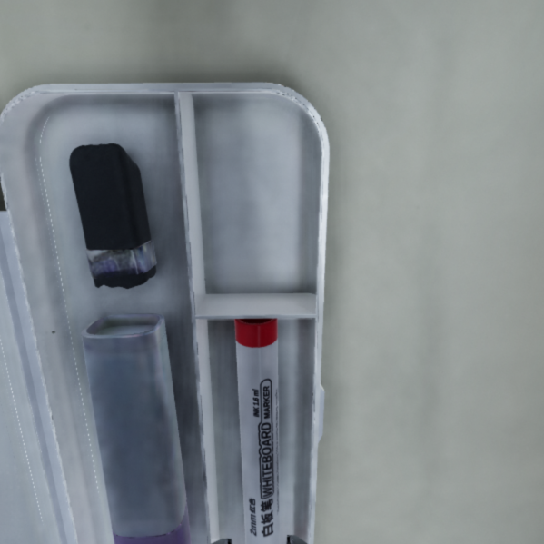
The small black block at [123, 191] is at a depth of 0.090 meters.
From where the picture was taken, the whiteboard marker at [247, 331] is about 0.105 meters away.
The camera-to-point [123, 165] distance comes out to 0.089 meters.
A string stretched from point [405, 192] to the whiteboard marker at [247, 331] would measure 0.068 meters.
